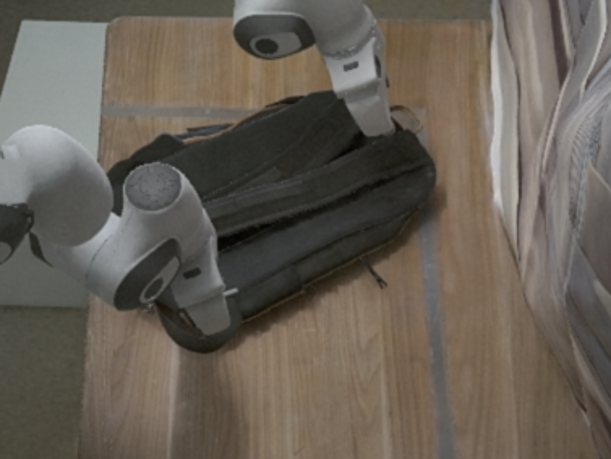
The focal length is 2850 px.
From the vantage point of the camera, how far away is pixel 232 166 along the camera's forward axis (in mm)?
3981

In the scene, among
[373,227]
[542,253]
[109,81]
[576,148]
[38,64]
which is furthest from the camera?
[38,64]

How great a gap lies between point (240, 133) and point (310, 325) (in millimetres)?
333

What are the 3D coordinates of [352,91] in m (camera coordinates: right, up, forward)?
(0.063, 0.185, 3.835)

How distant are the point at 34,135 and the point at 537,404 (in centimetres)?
89.4

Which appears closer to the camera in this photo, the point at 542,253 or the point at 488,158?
the point at 542,253

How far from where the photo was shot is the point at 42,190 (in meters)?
3.16

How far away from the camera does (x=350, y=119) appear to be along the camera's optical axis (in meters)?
4.03

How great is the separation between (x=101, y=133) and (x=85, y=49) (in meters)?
1.04

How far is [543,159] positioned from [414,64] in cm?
56.6

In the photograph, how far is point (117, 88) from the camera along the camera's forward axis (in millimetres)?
4186

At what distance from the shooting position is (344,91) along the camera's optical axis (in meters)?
3.83

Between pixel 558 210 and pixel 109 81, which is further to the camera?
pixel 109 81

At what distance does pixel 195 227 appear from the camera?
350.7 cm

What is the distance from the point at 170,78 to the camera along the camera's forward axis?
4.20m

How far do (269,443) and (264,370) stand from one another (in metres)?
0.13

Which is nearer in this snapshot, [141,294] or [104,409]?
[141,294]

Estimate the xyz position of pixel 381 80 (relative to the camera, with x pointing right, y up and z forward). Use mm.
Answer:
(105, 205, 3918)

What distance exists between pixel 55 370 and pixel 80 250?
1516 mm

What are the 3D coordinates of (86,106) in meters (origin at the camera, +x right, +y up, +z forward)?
(-0.385, 0.217, 5.018)

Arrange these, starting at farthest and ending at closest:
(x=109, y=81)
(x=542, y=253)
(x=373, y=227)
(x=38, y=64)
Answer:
(x=38, y=64) → (x=109, y=81) → (x=373, y=227) → (x=542, y=253)

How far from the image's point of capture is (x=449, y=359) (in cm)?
380.0

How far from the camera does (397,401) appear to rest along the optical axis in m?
3.74
